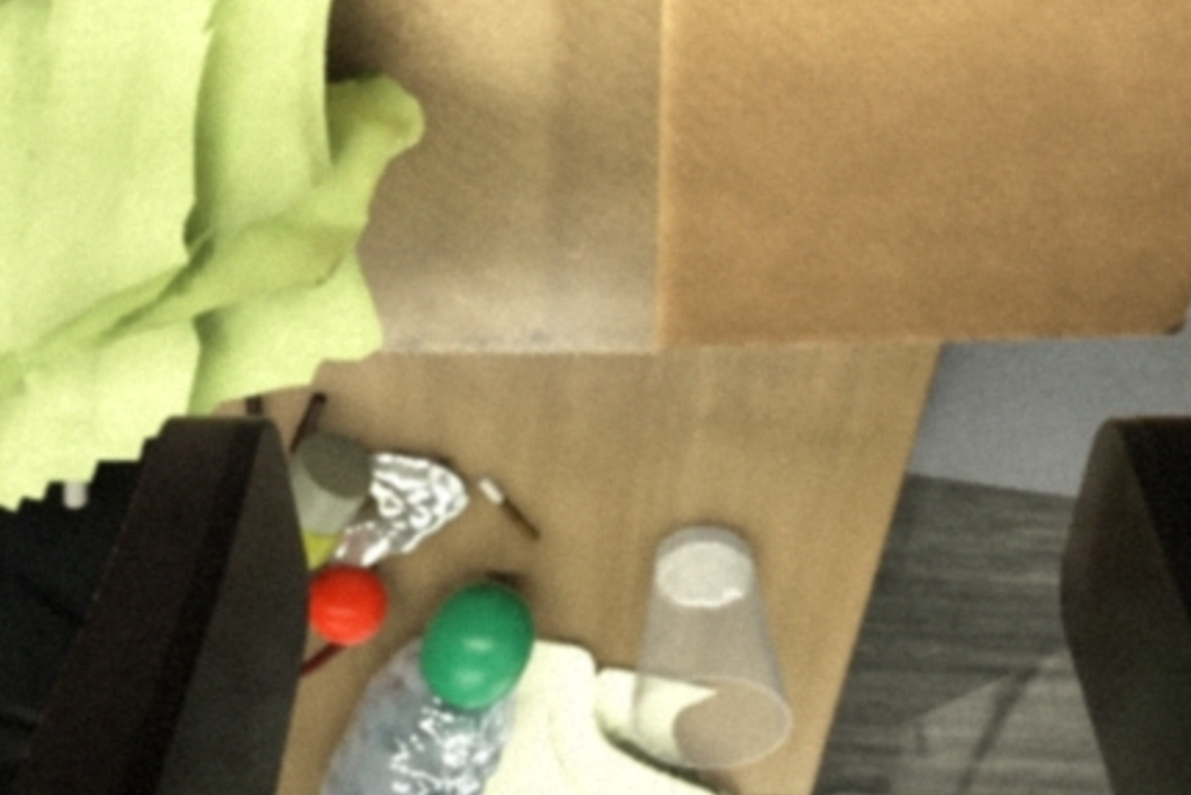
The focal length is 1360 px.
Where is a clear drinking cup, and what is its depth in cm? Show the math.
Pixel: (738, 702)
Edges: (710, 526), (710, 766)
Apparent size = 766 - 526 = 240 px
True size: about 12.6 cm
Distance = focal length * true size / apparent size = 1360 * 12.6 / 240 = 71.4 cm
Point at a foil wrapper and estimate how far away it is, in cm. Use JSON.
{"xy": [427, 502], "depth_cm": 74.2}
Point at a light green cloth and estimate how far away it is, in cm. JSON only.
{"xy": [142, 120], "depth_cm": 22.4}
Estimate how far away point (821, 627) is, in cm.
82.8
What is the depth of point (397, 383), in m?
0.70
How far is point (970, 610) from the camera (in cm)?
197.6
